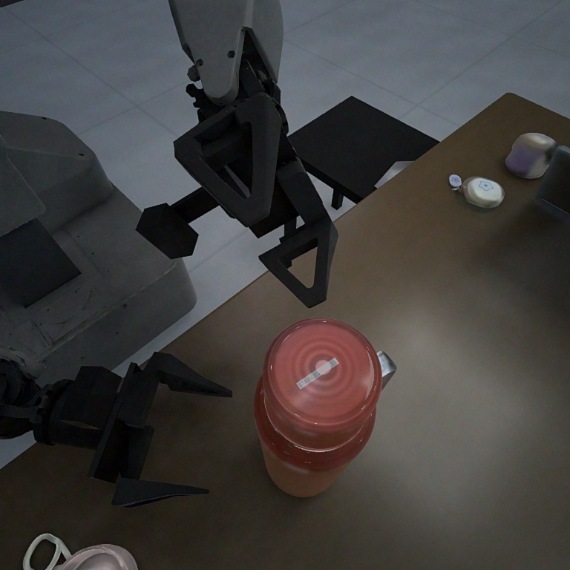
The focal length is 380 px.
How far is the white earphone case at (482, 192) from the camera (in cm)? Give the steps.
Physical span ~ 8.9 cm
Edges: (449, 181), (503, 199)
Span in pixels = sqrt((503 - 449)**2 + (199 - 181)**2) = 57 px
Distance = focal length * physical span / span in pixels = 380 * 8.9 / 57 = 59.3 cm
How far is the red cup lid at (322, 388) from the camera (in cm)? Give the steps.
Physical span ~ 7.3 cm
Edges: (322, 317), (322, 451)
Span in pixels = 451 - 317 = 134 px
Distance = focal length * physical span / span in pixels = 380 * 7.3 / 134 = 20.7 cm
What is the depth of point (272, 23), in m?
0.37
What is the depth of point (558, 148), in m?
0.44
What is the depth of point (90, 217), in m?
0.88
